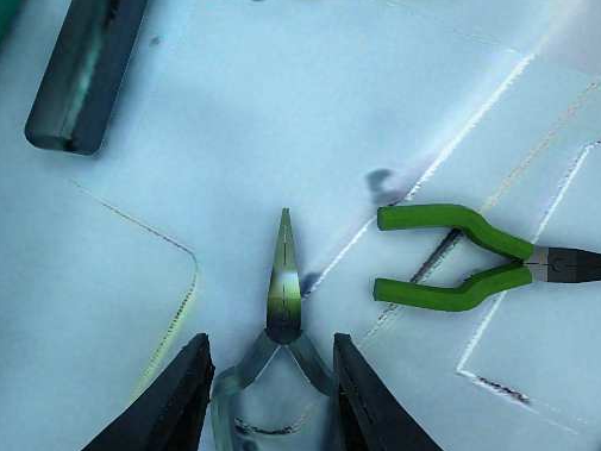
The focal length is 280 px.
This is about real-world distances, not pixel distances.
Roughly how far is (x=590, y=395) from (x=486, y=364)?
0.041m

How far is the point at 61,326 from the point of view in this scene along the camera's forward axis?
0.115 meters

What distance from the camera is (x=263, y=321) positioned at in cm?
11.7

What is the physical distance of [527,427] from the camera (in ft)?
0.404

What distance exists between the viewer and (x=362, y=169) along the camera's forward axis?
0.114 meters

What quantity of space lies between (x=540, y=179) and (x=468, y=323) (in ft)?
0.206

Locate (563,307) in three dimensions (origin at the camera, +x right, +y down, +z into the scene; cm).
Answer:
(10.1, 3.1, 12.0)

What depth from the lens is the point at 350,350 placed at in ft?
0.290

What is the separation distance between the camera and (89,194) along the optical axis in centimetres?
11.2

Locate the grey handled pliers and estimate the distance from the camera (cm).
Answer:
(283,287), 11.0 cm

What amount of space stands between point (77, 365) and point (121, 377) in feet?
0.063

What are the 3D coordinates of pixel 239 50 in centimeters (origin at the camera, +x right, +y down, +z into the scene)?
(-2.5, -7.1, 10.9)

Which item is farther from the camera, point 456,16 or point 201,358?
point 456,16

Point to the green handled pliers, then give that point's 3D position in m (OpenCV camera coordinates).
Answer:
(524, 261), at (0.081, 0.013, 0.112)

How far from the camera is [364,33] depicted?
4.35 inches

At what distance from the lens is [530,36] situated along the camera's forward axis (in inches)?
4.43

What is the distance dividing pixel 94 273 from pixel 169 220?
38 mm

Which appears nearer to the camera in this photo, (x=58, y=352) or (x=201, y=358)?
(x=201, y=358)
